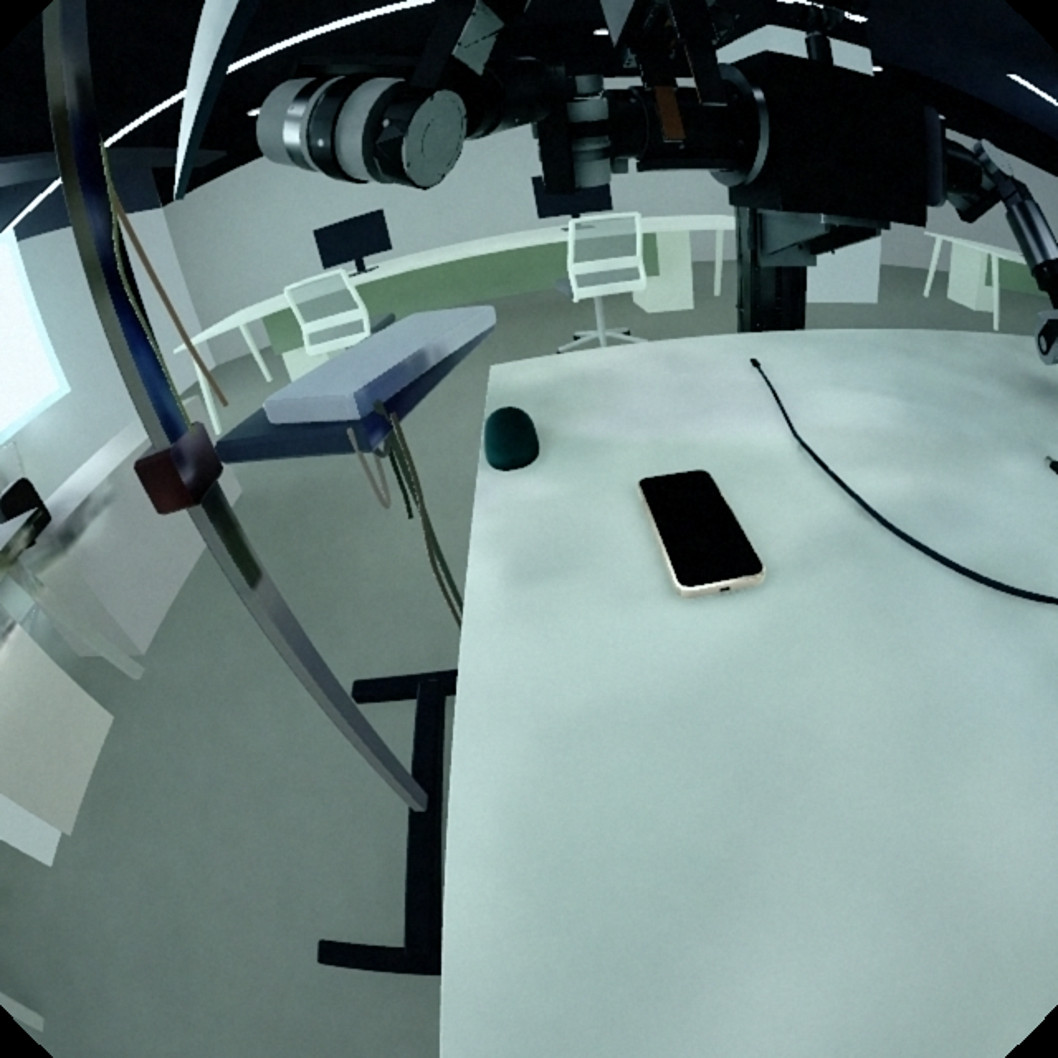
how wide would u say the dark mouse at 500,437 is
(Unit: cm) No need to be exact. Answer in a sentence. -> The dark mouse at 500,437 is approximately 6 centimetres in width.
Estimate, in the real 3D scene, the distance from the black usb cable at 888,524 to the dark mouse at 500,437. (Unit: cm) No need to be exact. Answer in a sentence. -> A straight line from the black usb cable at 888,524 to the dark mouse at 500,437 would be 41 centimetres long.
